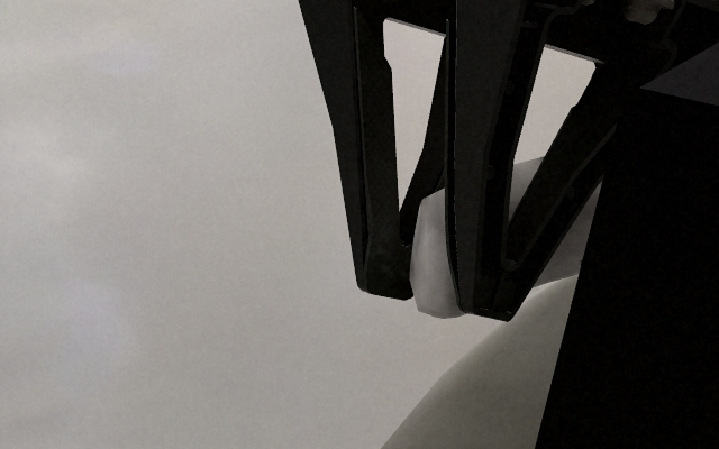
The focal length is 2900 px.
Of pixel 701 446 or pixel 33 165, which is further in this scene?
pixel 33 165

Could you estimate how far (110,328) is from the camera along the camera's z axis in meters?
1.584

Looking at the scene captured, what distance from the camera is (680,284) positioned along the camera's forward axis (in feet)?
1.504

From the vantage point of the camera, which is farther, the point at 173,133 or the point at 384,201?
the point at 173,133

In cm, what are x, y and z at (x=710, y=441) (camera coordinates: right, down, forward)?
(5.7, 3.5, 46.9)

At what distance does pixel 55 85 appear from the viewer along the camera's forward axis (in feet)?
6.048

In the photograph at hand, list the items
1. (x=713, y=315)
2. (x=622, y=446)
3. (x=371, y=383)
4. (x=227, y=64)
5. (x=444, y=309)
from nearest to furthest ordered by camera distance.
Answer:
(x=713, y=315) < (x=622, y=446) < (x=444, y=309) < (x=371, y=383) < (x=227, y=64)

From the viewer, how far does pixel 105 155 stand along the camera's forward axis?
176.2 cm

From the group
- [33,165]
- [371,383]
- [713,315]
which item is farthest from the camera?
[33,165]

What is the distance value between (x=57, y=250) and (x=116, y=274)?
0.044 m

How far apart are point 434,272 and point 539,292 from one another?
0.476 ft

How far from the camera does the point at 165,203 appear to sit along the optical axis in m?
1.710

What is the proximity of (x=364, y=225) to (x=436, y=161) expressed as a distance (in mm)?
27

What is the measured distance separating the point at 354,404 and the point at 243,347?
82 mm

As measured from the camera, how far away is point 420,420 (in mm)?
691

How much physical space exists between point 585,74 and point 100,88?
0.312 metres

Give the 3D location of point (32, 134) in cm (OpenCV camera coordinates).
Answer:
(-20.1, -5.6, 178.4)

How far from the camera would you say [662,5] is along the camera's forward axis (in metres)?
0.587

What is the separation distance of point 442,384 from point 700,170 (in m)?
0.265

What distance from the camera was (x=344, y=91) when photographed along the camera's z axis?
1.968ft

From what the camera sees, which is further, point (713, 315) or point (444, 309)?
point (444, 309)

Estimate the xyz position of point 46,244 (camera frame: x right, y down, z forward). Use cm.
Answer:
(-18.0, 1.1, 166.5)

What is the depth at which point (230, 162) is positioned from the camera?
1.757 metres
